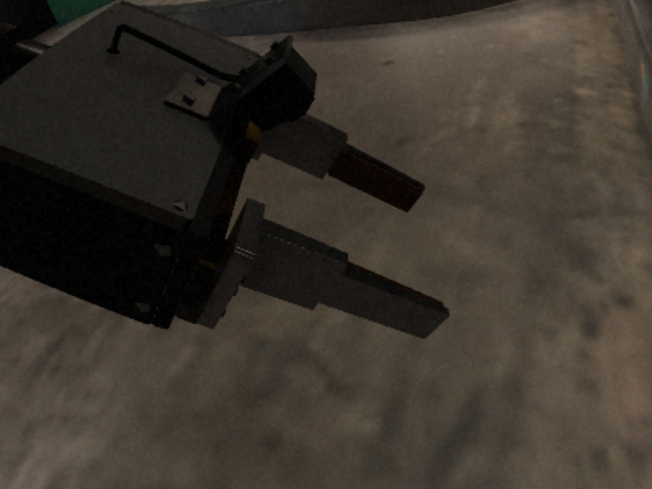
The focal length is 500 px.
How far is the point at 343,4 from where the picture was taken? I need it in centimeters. 109.4
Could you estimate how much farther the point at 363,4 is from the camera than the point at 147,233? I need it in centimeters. 94.8
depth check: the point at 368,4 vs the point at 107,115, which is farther point at 368,4
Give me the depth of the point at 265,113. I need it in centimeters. 16.7
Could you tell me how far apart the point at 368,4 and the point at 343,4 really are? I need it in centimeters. 6.3
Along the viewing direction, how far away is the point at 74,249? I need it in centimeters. 12.9
